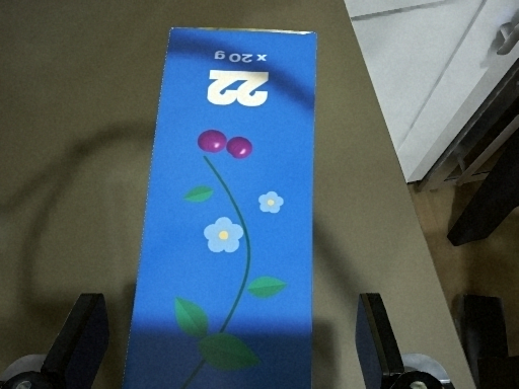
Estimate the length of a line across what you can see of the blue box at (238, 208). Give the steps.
Actual size ~ 5.5 cm
Endpoints: (146, 207), (312, 210)
Size in pixels = sqrt((312 - 146)**2 + (210 - 207)**2) = 166 px
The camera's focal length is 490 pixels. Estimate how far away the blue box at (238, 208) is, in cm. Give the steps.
Depth = focal length * actual size / size in pixels = 490 * 5.5 / 166 = 16.2 cm
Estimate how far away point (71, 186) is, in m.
0.347
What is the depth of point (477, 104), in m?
0.863
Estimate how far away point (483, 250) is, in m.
1.247
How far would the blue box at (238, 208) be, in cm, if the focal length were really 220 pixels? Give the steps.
Depth = focal length * actual size / size in pixels = 220 * 5.5 / 166 = 7.3 cm
